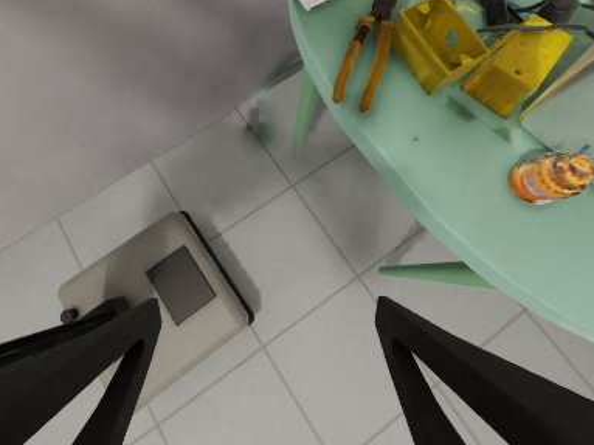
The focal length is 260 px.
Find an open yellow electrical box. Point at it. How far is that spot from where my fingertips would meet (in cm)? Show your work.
Where the fingertips would meet: at (267, 309), depth ~ 10.9 cm
Open yellow electrical box: at (424, 25), depth ~ 37.5 cm
Forward = object depth - fingertip depth = 37.5 - 10.9 = 26.6 cm
Right of the fingertips ~ 22.0 cm
Down from the fingertips ~ -29.2 cm
Total distance = sqrt(forward**2 + right**2 + down**2) = sqrt(26.6**2 + 22.0**2 + (-29.2)**2) = 45.2 cm
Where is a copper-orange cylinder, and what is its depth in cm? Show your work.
Location: (557, 179)
Edges: (548, 152), (561, 198)
Span in the image = sqrt((561 - 548)**2 + (198 - 152)**2) = 48 px
Actual span ~ 5.2 cm
Depth = focal length * actual span / span in the image = 260 * 5.2 / 48 = 28.2 cm
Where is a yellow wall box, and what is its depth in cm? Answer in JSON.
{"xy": [532, 65], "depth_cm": 31.1}
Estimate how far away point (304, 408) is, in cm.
93.3
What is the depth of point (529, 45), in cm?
31.7
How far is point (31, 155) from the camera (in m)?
0.79
